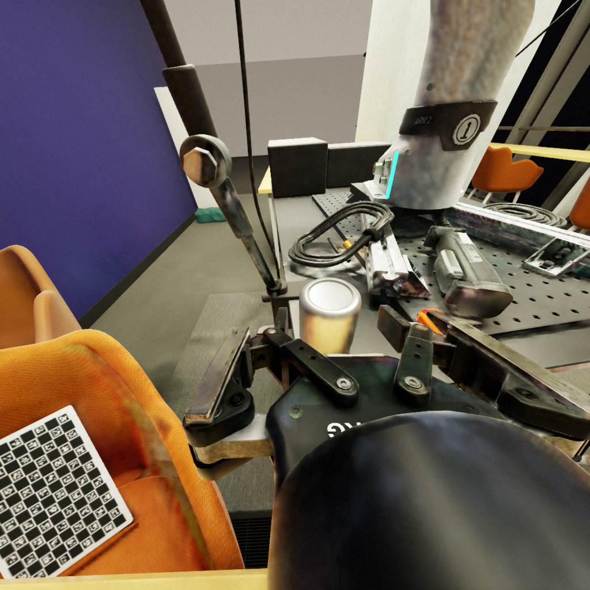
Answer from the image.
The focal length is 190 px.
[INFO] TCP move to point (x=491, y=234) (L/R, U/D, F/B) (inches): right 12.8, up 2.4, forward 8.2
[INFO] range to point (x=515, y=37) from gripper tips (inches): 15.9
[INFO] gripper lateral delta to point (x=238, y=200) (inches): left 3.6
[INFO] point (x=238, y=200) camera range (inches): 7.6
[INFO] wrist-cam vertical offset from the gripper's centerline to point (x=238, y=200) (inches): up 3.9
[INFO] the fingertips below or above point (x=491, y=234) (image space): below
